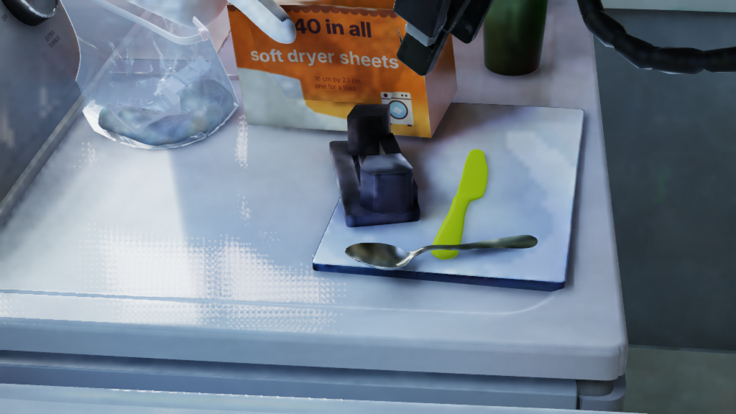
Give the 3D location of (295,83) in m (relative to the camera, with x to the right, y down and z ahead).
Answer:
(-0.066, -0.113, 1.106)

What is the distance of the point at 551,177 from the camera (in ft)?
3.370

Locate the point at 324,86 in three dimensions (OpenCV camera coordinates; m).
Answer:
(-0.040, -0.110, 1.098)

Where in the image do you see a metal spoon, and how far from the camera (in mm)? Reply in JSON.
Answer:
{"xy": [381, 256], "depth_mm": 922}

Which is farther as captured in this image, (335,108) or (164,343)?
(335,108)

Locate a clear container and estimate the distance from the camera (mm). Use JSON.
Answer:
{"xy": [159, 106], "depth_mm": 1143}

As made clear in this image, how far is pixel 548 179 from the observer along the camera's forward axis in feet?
3.360

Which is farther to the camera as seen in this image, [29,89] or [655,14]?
[655,14]

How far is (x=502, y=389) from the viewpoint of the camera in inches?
33.55

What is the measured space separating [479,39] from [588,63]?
0.129 metres

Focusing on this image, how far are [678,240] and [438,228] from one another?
3.181 ft

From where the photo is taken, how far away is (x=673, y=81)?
1.708m

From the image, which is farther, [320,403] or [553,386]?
[553,386]

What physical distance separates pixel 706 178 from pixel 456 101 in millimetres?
734

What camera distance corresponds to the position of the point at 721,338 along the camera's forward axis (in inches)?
75.51

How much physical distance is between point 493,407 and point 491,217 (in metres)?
0.232

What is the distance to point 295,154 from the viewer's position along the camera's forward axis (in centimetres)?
109.1

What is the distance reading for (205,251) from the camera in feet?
3.136

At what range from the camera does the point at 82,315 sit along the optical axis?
881 mm

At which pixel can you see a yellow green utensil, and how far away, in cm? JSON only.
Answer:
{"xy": [474, 178], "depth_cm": 102.3}

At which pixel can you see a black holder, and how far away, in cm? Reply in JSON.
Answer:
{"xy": [387, 165], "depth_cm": 96.3}
